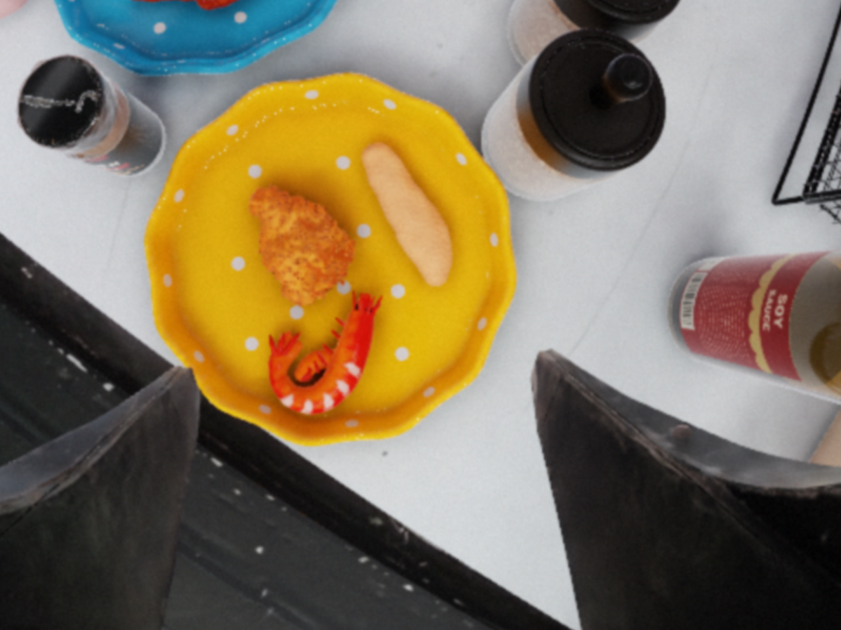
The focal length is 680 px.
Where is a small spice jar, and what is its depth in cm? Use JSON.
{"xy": [139, 148], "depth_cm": 33.4}
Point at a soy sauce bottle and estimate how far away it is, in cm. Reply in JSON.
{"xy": [739, 306], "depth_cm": 27.7}
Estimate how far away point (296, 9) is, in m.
0.35
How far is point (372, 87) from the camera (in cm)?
34.0
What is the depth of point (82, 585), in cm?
8.9
